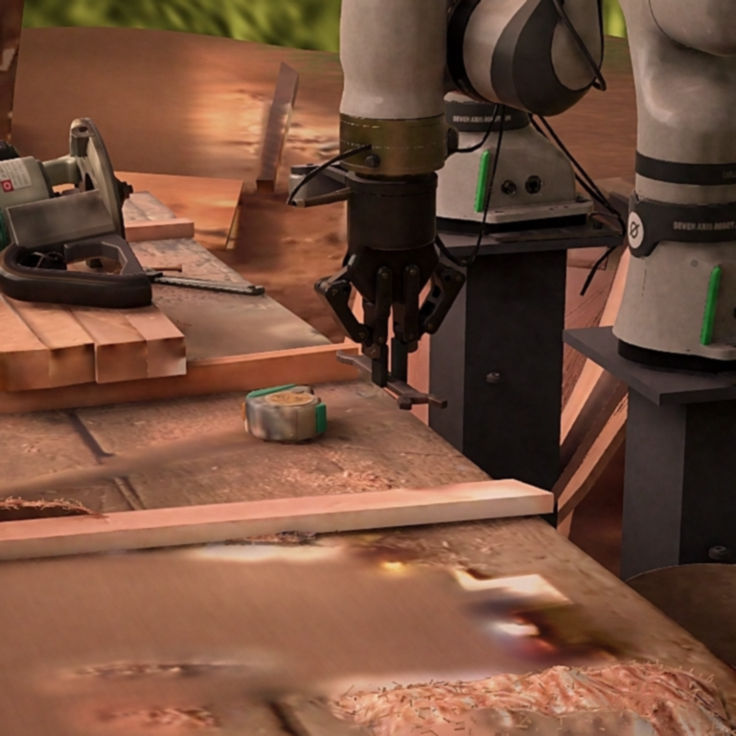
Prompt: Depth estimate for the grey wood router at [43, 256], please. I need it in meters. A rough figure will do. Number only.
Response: 2.0

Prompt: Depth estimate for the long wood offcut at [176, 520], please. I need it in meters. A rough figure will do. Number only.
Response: 1.6

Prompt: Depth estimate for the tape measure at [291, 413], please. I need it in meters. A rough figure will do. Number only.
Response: 1.8

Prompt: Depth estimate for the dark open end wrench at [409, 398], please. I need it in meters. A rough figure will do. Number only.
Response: 1.7

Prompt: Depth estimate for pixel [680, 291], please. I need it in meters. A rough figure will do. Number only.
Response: 1.9

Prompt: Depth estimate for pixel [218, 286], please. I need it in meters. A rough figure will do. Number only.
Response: 2.3

